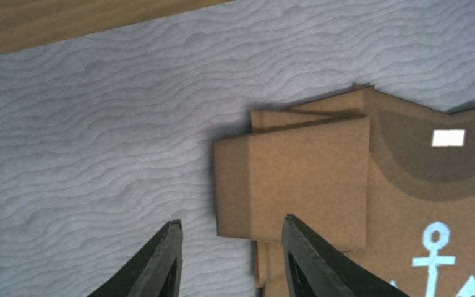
- L/R offset to pixel <67, 132> from the tips?
- 10.1 centimetres left
- aligned with pixel <77, 117> within 4 centimetres?
- No
- Camera view: pixel <471, 252> left or right of the gripper?
- Right
